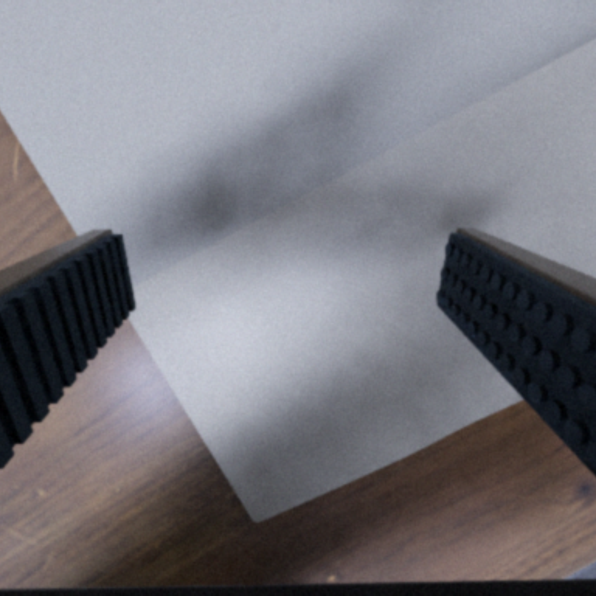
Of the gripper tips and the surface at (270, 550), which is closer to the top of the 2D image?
the gripper tips
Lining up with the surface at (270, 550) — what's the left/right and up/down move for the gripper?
left 7 mm / down 142 mm
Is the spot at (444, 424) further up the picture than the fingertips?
no
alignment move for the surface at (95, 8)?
left 64 mm / up 70 mm
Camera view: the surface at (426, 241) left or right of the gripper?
right
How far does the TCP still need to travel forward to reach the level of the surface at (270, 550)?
6 mm
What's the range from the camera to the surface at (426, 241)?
138 mm
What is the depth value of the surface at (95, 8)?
123 mm
